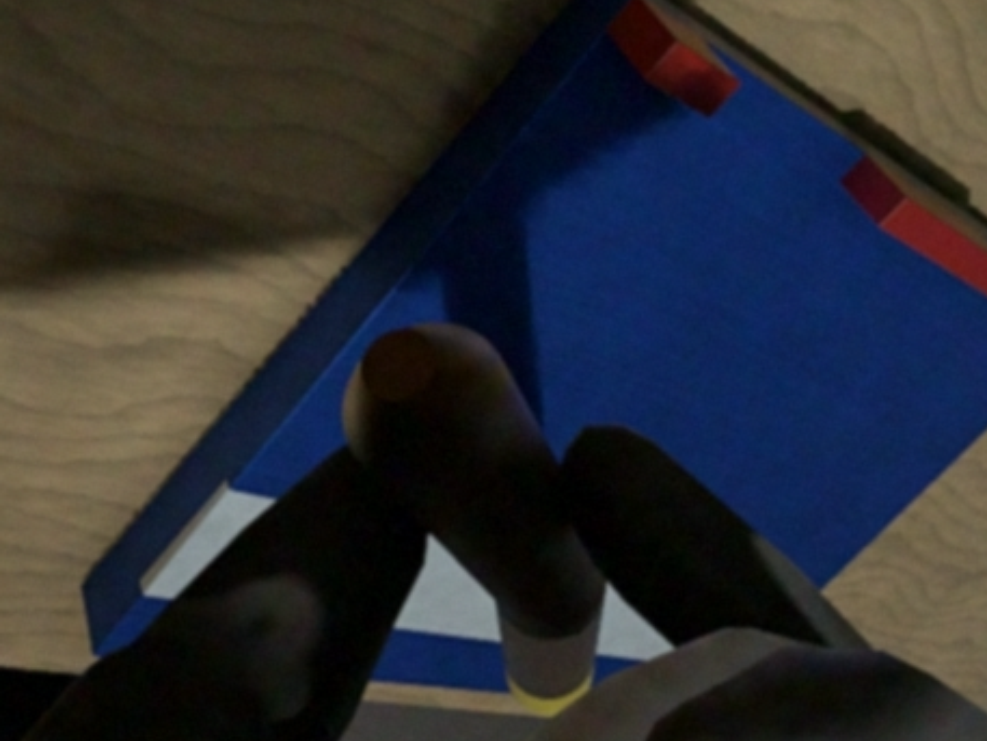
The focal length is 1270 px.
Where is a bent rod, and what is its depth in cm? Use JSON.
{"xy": [448, 381], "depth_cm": 8.2}
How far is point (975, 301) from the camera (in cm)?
22.9
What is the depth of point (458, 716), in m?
1.913
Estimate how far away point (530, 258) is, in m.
0.173
